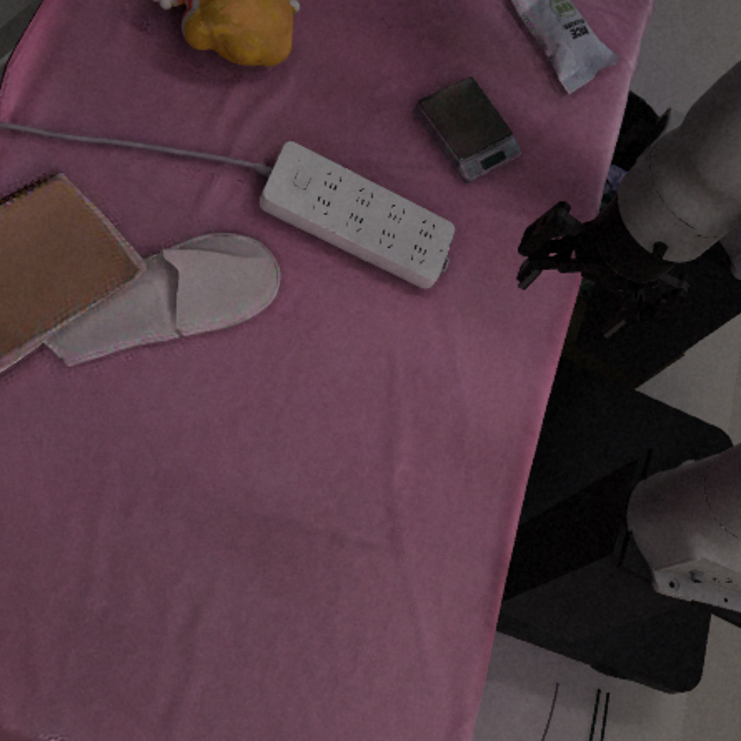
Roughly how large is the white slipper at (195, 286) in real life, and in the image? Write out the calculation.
Physical span ≈ 22.8 cm
Endpoints: (79, 315), (277, 266)
Apparent span = √((277 − 79)² + (315 − 266)²) = 204 px
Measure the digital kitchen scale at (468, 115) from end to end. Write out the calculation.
Physical span ≈ 12.6 cm
Endpoints: (440, 90), (496, 169)
Apparent span = √((496 − 440)² + (169 − 90)²) = 97 px
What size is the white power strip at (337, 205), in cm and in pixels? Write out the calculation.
Physical span ≈ 25.6 cm
Endpoints: (254, 164), (449, 261)
Apparent span = √((449 − 254)² + (261 − 164)²) = 218 px
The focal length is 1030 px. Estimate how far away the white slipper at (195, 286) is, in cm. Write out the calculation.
Distance from the camera = focal length × physical span / apparent span = 1030 × 22.8 / 204 = 115.1 cm
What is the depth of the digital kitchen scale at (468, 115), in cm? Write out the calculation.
Distance from the camera = focal length × physical span / apparent span = 1030 × 12.6 / 97 = 133.8 cm
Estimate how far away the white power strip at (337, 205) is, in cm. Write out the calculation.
Distance from the camera = focal length × physical span / apparent span = 1030 × 25.6 / 218 = 121.0 cm
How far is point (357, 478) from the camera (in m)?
1.16
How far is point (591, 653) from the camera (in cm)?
184.5
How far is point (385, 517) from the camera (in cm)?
115.8
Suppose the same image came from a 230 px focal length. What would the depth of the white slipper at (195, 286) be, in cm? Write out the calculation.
Distance from the camera = focal length × physical span / apparent span = 230 × 22.8 / 204 = 25.7 cm
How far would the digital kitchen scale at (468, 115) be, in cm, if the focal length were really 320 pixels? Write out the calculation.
Distance from the camera = focal length × physical span / apparent span = 320 × 12.6 / 97 = 41.6 cm
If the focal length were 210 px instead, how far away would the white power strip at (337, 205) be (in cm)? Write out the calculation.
Distance from the camera = focal length × physical span / apparent span = 210 × 25.6 / 218 = 24.7 cm
